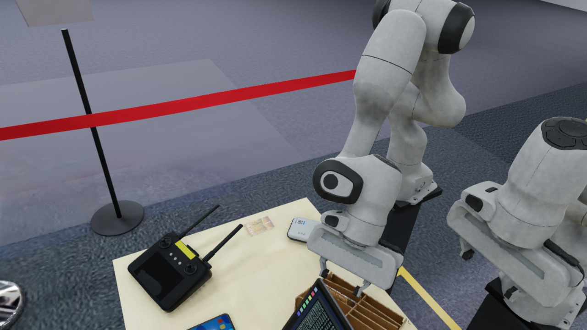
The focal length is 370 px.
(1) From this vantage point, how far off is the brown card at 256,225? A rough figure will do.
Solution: approx. 1.13 m
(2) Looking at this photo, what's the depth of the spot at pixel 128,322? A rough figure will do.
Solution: approx. 0.86 m
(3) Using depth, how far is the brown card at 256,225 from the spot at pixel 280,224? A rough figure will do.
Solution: approx. 0.07 m
